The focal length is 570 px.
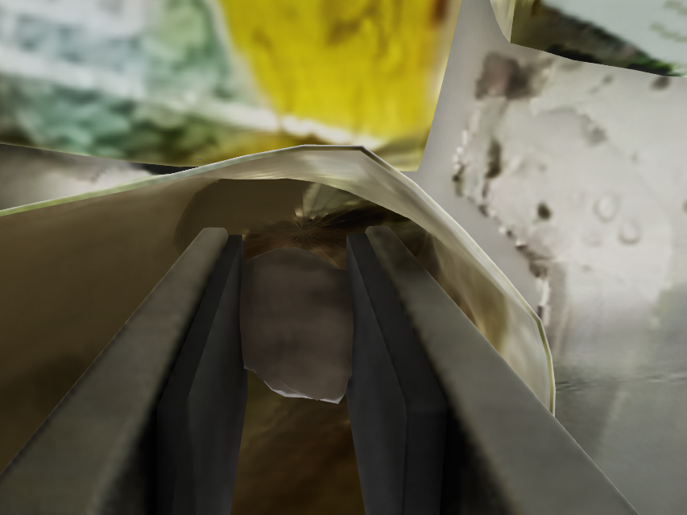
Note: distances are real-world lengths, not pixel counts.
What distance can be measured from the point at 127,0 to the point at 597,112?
131mm

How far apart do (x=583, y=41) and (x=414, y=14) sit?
0.140 ft

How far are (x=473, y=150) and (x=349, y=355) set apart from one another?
0.103 meters

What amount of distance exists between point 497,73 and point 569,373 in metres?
0.087

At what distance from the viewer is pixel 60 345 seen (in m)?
0.096

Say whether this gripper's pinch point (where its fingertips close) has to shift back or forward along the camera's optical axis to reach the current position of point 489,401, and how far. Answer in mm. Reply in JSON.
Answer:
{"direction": "back", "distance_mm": 53}

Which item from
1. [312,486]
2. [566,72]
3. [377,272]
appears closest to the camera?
[377,272]

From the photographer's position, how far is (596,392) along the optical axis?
0.154 meters

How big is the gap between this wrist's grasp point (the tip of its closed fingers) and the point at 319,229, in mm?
73

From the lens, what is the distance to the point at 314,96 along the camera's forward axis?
128 millimetres

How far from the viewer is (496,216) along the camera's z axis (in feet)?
0.568

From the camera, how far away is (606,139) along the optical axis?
0.560ft

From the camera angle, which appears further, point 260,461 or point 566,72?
point 566,72

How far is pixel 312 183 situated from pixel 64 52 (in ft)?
0.236

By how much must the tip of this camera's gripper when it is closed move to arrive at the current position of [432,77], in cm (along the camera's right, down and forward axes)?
(2.8, -5.0, 3.3)

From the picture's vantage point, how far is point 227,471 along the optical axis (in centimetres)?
6.7

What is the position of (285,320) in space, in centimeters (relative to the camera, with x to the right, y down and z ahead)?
(-0.8, 0.9, 8.1)

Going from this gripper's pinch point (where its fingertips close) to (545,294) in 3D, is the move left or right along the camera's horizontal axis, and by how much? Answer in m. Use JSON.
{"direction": "right", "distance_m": 0.070}

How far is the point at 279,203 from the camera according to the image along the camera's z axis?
16.4 cm

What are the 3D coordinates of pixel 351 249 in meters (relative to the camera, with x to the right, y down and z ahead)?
(0.001, -0.001, 0.083)

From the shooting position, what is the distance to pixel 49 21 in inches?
4.51

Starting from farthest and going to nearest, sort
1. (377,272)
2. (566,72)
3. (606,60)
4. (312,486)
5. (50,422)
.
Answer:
(566,72)
(606,60)
(312,486)
(377,272)
(50,422)

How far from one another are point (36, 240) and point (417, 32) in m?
0.088

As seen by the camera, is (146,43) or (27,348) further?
(146,43)

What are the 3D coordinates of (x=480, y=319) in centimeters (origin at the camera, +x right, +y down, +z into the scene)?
(2.4, 1.1, 10.2)

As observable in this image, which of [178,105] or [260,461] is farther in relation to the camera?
[178,105]

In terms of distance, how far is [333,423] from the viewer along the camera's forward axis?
0.376 feet
